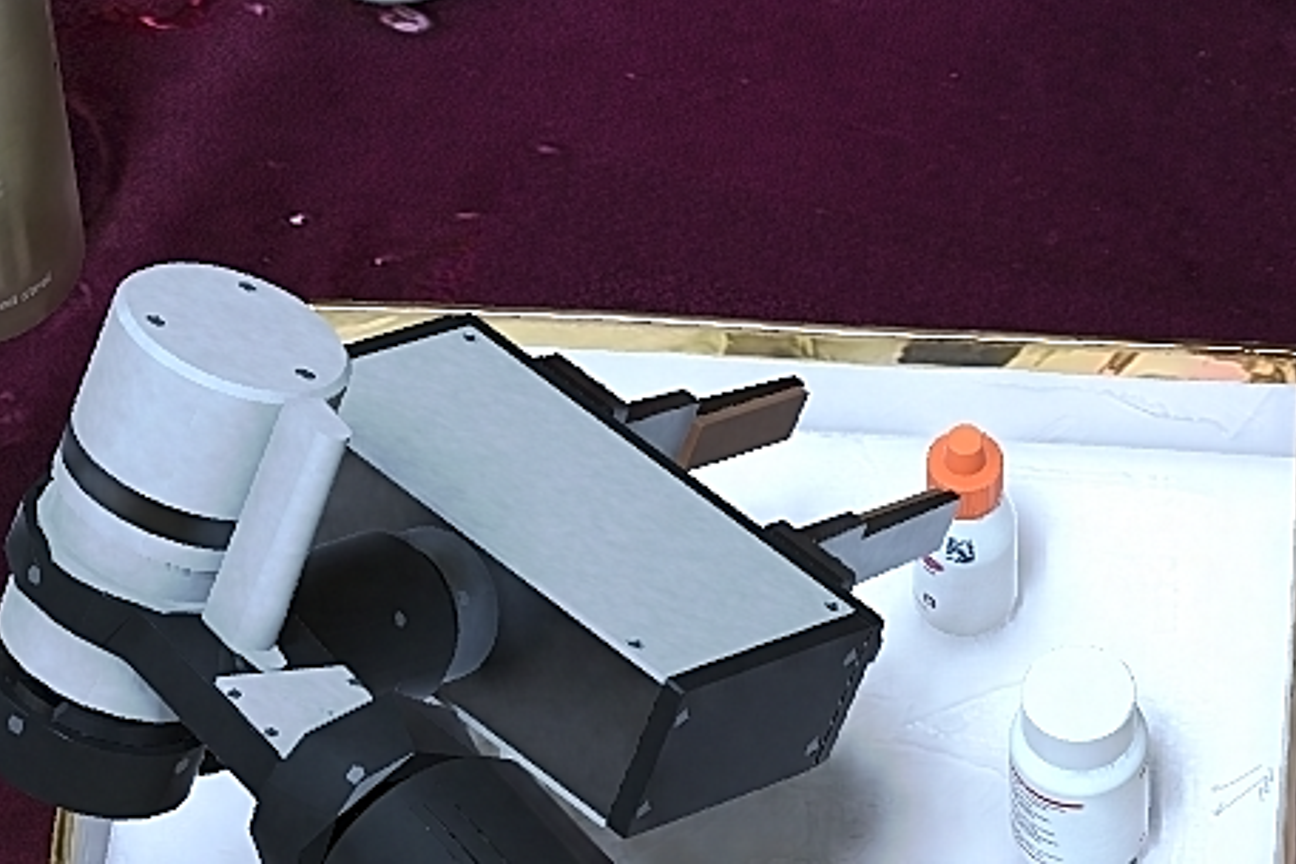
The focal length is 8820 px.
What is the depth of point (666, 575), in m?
2.108
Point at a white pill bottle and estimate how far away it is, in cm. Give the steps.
Pixel: (1055, 802)
Edges: (1009, 785), (1147, 785)
Span in the image = 1147 - 1009 = 138 px
Real span ≈ 3.5 cm
Depth = focal length × real span / span in the image = 8820 × 3.5 / 138 = 223.7 cm
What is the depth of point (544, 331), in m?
2.352
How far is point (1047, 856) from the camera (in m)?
2.269
